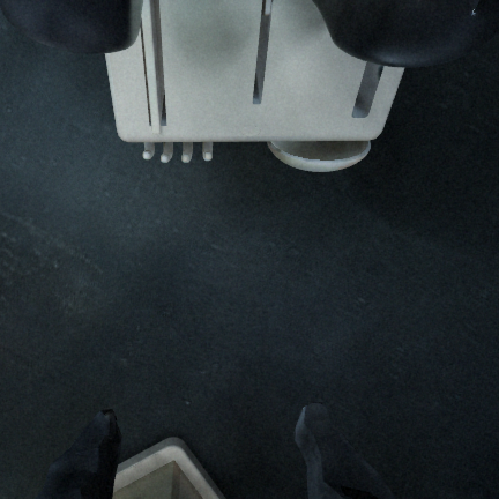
Which way is the spot at pixel 61,357 from the fingertips, left or right, and how far? -> left: 82 millimetres
I'm aiming for the spot at pixel 263,35: left or right from here? -> right
I need to line up with the spot at pixel 176,61. How far sideways? -> left: 8 millimetres
